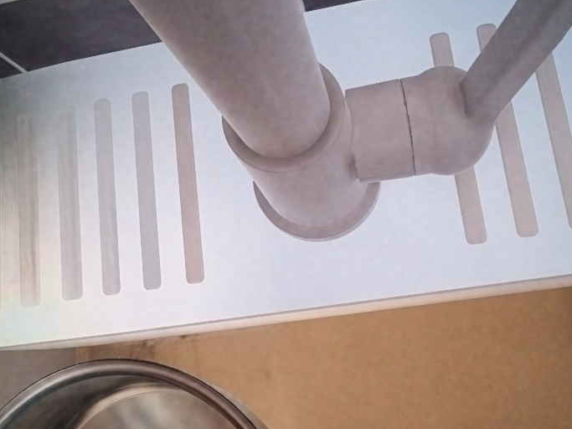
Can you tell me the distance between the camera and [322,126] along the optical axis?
15.5 centimetres

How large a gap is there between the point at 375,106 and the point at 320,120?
30mm

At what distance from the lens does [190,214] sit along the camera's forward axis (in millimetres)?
239

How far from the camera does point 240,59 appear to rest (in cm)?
10.5

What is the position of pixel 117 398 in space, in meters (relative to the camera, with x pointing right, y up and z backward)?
(-0.049, -0.054, -0.174)

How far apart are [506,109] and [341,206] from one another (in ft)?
0.248

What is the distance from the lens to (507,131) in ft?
0.727

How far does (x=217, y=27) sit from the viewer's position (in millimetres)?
93

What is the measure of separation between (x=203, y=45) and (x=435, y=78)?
9.5 cm

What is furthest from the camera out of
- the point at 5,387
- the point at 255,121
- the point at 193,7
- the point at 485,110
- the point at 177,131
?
the point at 5,387

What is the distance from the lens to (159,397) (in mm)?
171

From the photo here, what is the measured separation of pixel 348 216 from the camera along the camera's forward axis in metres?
0.219

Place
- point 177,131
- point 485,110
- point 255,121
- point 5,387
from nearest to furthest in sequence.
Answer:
point 255,121 < point 485,110 < point 177,131 < point 5,387

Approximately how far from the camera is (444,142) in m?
0.171

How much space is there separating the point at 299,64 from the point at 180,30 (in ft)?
0.107

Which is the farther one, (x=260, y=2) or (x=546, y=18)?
(x=546, y=18)

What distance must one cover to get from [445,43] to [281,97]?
0.132m

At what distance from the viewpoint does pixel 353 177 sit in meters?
0.193

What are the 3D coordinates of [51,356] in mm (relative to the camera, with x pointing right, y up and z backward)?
(-124, -75, -314)

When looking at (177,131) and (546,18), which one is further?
(177,131)

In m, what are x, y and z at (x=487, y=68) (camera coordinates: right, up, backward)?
(0.050, 0.037, -0.149)

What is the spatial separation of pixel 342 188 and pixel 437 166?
0.031m

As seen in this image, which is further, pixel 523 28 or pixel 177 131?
pixel 177 131
